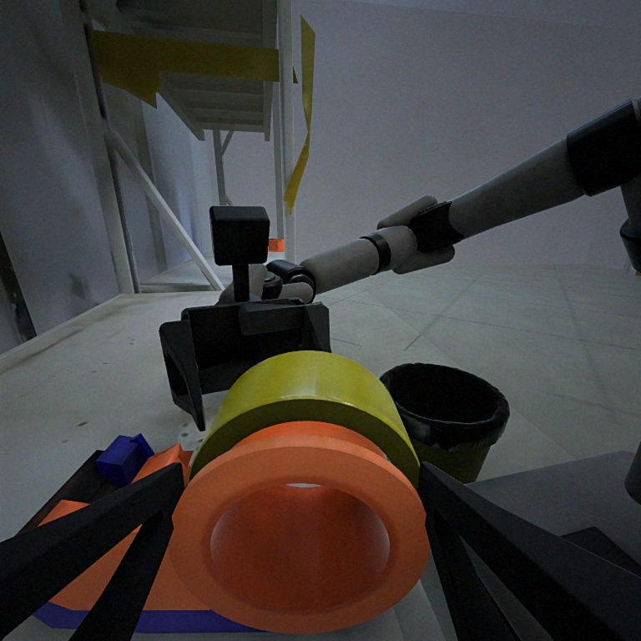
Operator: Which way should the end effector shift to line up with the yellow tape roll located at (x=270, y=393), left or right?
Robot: left
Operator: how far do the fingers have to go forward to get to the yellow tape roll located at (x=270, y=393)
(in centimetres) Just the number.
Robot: 1.3
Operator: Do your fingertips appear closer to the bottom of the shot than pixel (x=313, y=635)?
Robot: no
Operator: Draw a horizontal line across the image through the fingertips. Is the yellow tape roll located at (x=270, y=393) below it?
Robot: no
